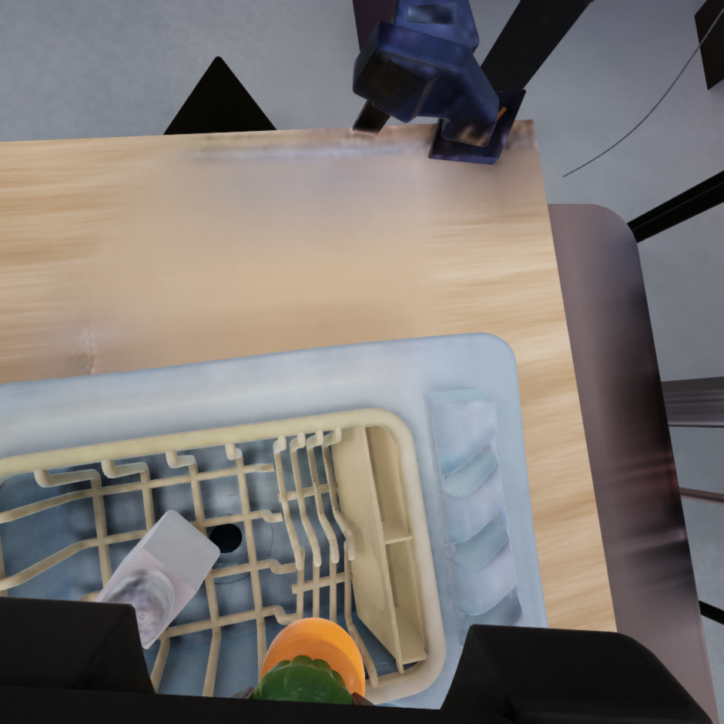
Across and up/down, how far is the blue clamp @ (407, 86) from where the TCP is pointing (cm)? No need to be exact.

Right 5 cm, then up 24 cm

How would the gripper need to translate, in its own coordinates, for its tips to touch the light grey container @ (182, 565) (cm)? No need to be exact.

Left 5 cm, then up 1 cm, then forward 5 cm

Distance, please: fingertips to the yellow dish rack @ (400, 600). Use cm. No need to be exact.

10 cm

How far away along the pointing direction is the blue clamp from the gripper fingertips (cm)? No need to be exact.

17 cm

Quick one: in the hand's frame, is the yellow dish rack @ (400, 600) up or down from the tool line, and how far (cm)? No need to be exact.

Down 3 cm

